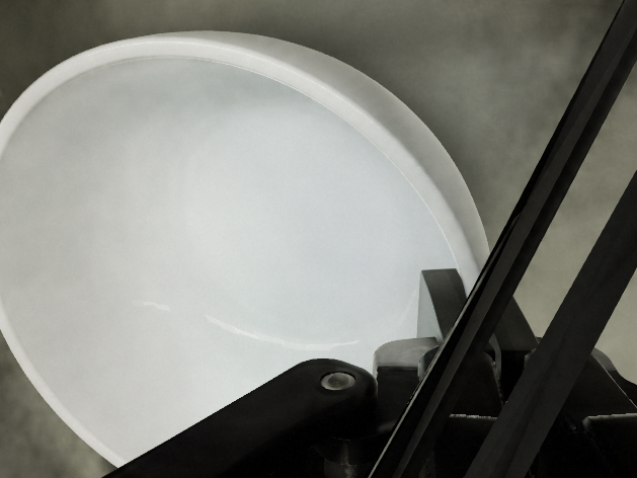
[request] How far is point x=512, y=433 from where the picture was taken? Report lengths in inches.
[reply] 3.4 in
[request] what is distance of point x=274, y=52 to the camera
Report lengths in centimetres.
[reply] 15.0 cm
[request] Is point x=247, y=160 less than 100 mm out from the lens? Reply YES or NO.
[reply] NO
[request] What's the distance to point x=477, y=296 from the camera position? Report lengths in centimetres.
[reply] 9.5 cm
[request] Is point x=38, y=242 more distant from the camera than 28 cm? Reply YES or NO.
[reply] NO
